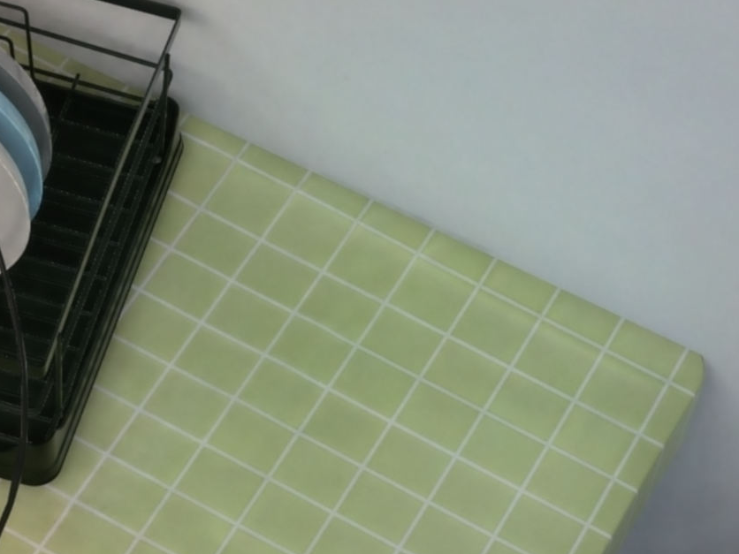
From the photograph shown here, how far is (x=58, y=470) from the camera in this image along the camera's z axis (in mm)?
1596

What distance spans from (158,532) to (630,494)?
304 mm

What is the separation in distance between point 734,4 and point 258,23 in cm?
34.8

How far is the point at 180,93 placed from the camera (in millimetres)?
1757

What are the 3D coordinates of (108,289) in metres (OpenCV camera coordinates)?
(-0.170, 0.008, 1.666)

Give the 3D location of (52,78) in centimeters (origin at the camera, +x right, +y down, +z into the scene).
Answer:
(-21.9, -13.7, 177.3)

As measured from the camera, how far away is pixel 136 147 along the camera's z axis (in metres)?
1.735

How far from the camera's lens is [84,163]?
1691 mm

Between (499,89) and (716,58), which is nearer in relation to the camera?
(716,58)

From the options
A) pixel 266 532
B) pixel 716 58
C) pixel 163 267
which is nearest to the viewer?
pixel 716 58

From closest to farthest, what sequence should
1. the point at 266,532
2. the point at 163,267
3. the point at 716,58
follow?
1. the point at 716,58
2. the point at 266,532
3. the point at 163,267

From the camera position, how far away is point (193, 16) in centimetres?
168.7

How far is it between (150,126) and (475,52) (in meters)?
0.226

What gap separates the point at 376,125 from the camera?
5.524 feet

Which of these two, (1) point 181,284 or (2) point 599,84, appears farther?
(1) point 181,284

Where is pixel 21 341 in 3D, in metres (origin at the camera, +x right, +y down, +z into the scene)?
(-0.177, 0.033, 1.301)

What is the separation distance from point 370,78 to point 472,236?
0.469ft

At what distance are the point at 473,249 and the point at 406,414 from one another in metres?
0.142

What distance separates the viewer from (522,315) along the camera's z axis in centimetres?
170.8

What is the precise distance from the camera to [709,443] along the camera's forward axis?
1778 mm

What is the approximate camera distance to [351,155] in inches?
67.75

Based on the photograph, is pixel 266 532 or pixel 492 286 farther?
pixel 492 286

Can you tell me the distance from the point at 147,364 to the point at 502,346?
0.235m
